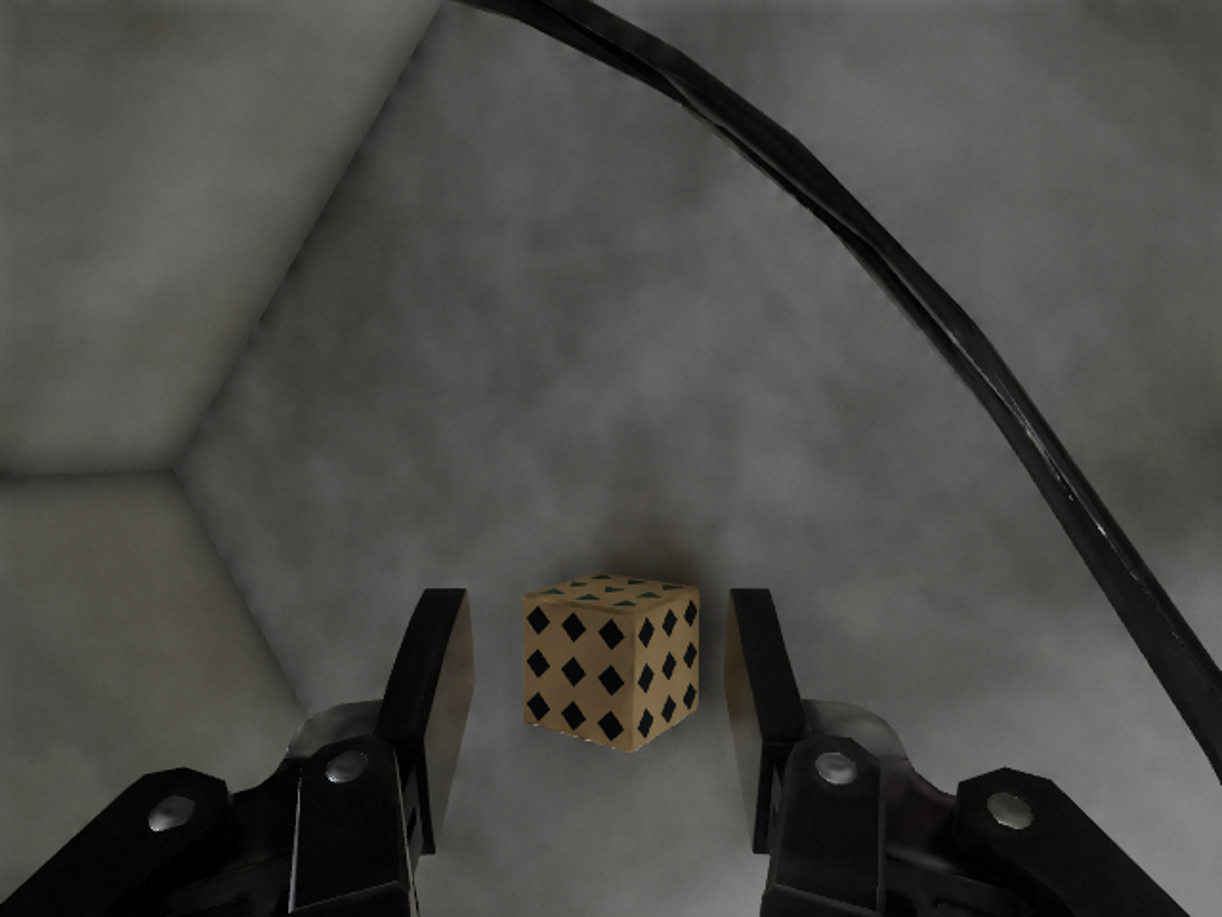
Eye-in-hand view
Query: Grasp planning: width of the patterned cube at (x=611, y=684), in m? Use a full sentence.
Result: A gripper closing on the patterned cube at (x=611, y=684) needs an opening of about 0.039 meters.
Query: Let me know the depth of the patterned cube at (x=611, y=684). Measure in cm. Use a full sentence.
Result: The depth of the patterned cube at (x=611, y=684) is 16.1 centimeters.
